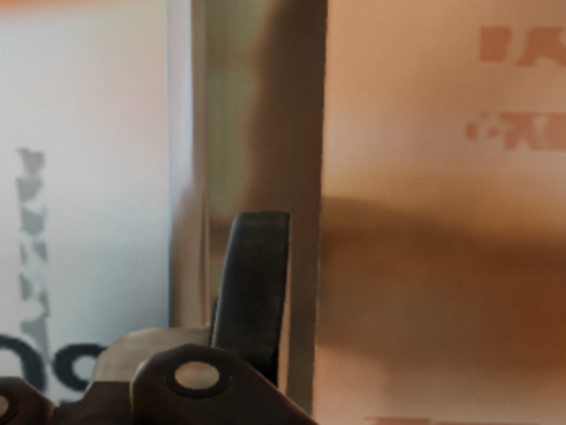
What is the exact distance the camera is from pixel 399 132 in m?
0.160

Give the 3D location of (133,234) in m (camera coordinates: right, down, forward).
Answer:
(-0.018, 0.003, 0.150)

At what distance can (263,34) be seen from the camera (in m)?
0.224

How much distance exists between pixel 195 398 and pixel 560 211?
0.226 ft

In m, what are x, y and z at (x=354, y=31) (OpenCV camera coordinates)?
(0.009, -0.023, 0.155)

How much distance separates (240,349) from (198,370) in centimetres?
1.1

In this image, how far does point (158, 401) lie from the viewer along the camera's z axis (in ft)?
0.371

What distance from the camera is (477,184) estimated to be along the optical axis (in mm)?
163

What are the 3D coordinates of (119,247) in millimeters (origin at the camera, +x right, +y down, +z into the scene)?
(-20, 4, 151)

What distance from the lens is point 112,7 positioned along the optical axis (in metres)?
0.140

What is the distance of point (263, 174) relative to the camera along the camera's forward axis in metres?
0.235

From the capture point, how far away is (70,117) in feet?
0.478

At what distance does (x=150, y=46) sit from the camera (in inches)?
5.58

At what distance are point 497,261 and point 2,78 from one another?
6.9cm

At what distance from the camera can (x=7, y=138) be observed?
0.147m
